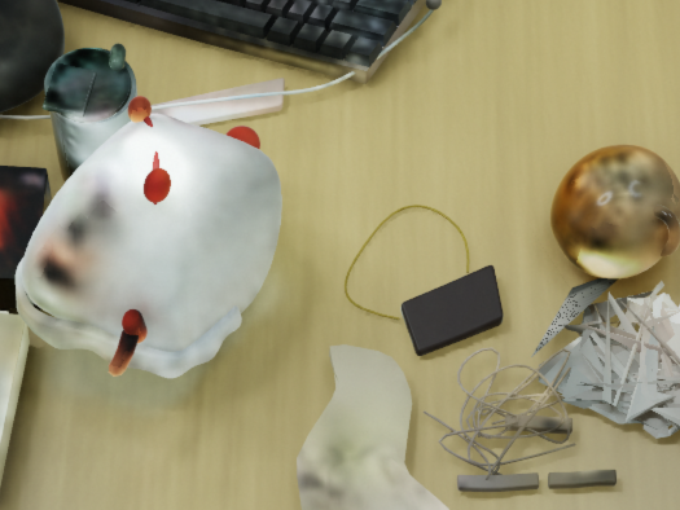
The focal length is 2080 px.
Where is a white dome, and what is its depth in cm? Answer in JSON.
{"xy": [181, 280], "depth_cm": 166.4}
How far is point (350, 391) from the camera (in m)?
1.73
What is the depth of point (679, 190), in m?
1.75
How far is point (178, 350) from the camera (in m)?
1.71
